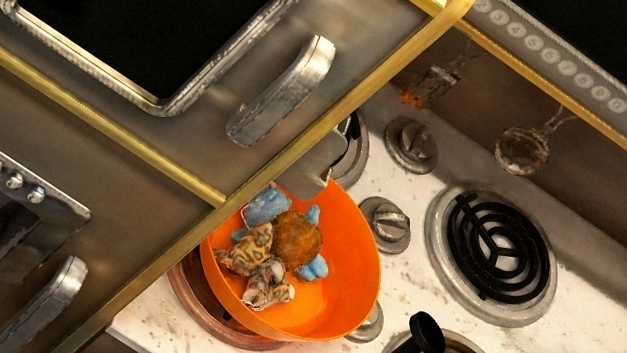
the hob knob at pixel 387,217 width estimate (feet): 0.1
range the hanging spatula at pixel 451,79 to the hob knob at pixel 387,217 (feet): 0.4
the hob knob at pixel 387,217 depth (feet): 6.7
